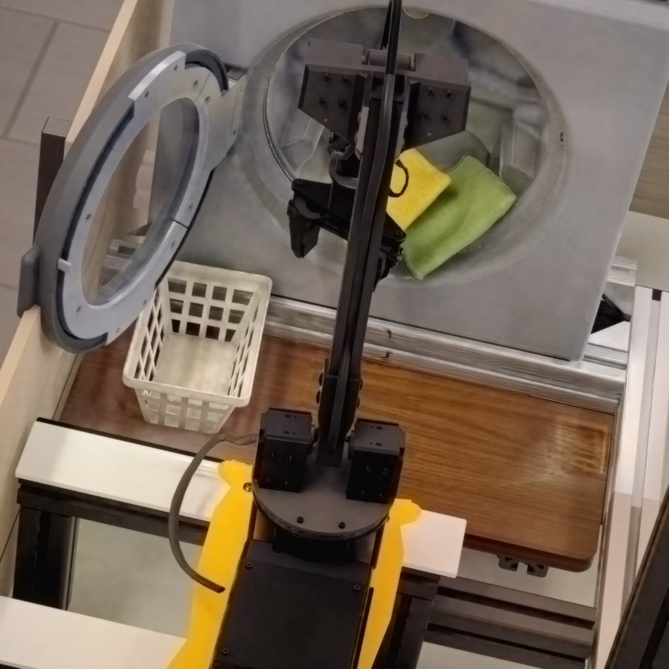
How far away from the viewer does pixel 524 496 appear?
1935mm

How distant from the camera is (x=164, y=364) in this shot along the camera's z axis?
1.98 meters

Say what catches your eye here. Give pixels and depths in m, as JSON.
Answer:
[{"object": "white basket", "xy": [176, 381], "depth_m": 1.971}, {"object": "washing machine door", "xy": [149, 128], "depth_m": 1.751}]

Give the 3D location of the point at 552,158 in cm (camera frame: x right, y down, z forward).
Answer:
(17.1, -13.8, 190.2)

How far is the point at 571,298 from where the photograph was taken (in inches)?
77.01

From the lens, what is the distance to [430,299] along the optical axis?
6.504ft

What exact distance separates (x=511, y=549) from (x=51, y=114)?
1.83 meters

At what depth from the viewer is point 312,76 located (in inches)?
59.31

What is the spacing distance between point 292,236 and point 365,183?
15.50 inches

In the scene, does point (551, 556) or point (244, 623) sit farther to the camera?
point (551, 556)

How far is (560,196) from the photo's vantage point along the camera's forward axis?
1.89 meters

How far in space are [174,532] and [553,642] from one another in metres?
0.31

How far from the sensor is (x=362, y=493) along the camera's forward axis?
5.352ft

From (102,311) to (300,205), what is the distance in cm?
18.4

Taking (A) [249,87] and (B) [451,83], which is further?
(A) [249,87]

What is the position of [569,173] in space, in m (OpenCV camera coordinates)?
(0.182, -0.124, 1.874)

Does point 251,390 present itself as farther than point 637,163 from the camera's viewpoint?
Yes

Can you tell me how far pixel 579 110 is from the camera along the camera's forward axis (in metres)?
1.83
